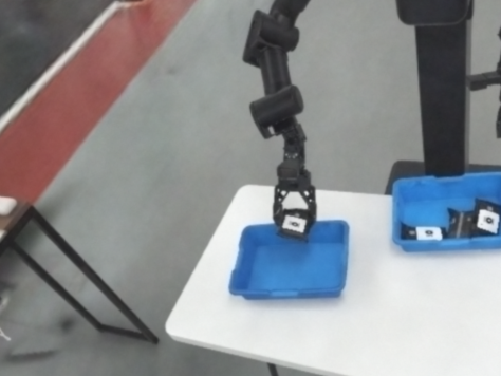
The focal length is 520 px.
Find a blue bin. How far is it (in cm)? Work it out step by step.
Location: (316, 260)
Edge pixels: (235, 261), (347, 258)
Span in the image = sqrt((347 - 235)**2 + (261 - 258)**2) = 112 px
Real span ~ 31.7 cm
Depth = focal length * real span / span in the image = 520 * 31.7 / 112 = 147.2 cm
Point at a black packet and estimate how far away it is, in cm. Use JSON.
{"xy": [295, 229], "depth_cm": 135.1}
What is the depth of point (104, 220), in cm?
297.4
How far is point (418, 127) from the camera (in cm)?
290.4
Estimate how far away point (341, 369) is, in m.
1.27
